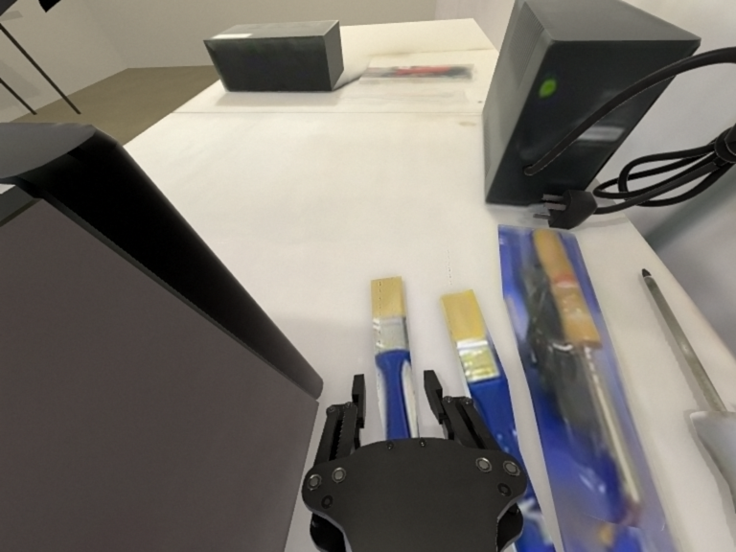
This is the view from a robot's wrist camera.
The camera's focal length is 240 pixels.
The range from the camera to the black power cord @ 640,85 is 16.4 centimeters.
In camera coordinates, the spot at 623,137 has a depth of 20.3 centimeters.
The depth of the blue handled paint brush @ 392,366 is 17.7 centimeters.
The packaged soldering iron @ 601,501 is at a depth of 12.2 centimeters.
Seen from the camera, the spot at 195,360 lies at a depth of 6.0 centimeters.
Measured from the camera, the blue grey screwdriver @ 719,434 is 13.6 centimeters away.
